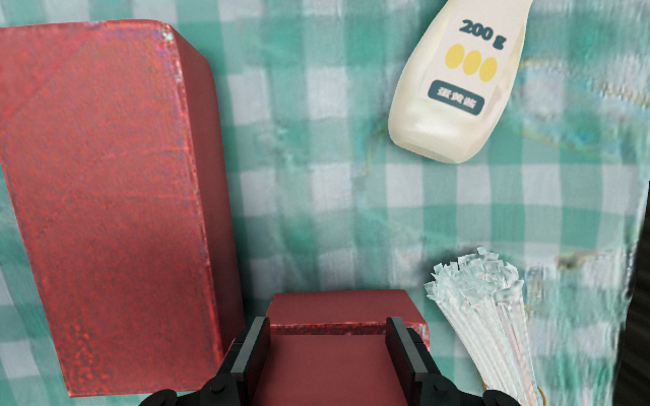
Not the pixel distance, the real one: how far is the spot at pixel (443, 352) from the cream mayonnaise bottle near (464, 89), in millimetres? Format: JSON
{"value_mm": 218}

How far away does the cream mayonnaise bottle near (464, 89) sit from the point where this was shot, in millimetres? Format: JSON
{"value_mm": 140}

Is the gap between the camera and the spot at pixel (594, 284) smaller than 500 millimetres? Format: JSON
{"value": true}

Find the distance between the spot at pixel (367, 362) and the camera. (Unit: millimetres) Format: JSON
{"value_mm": 120}

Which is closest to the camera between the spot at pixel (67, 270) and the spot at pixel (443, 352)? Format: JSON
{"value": "spot at pixel (67, 270)"}

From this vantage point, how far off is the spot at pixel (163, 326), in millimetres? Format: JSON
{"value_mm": 160}

